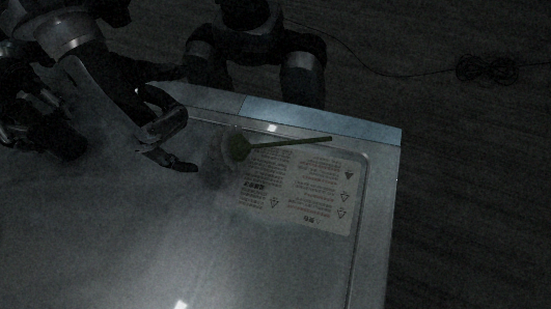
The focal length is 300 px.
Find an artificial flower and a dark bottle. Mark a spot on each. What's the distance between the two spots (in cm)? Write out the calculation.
Artificial flower: at (232, 151), depth ≈ 33.7 cm
Dark bottle: at (63, 143), depth ≈ 37.7 cm
Offset in the image plane ≈ 21.6 cm
Depth offset = 37.7 - 33.7 = 4.0 cm
Distance = √(offset in the image plane² + depth offset²) = √(21.6² + 4.0²) = 22.0 cm
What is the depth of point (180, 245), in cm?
33.1
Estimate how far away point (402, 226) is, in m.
1.113
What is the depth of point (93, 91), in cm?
22.1
